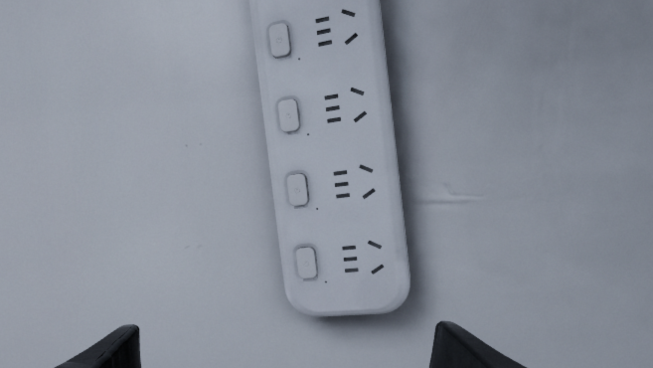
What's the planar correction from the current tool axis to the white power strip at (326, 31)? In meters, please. The sideways and vertical offset from the gripper's axis to the white power strip at (326, 31) is 0.022m to the right and 0.115m up.
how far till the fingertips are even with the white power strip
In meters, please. Still 0.135m.
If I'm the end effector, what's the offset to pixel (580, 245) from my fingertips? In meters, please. 0.161m to the right, 0.003m up and 0.100m forward, relative to the hand.
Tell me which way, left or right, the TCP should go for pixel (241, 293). My answer: left.
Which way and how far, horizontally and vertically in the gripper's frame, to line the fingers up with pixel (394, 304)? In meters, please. The in-plane displacement from the gripper axis to pixel (394, 304) amounts to 0.060m to the right and 0.029m down.
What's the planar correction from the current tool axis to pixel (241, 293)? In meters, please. The sideways and vertical offset from the gripper's axis to pixel (241, 293) is 0.029m to the left and 0.047m down.
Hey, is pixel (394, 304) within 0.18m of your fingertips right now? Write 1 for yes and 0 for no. 1
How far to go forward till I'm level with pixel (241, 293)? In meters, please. Estimated 0.143m.
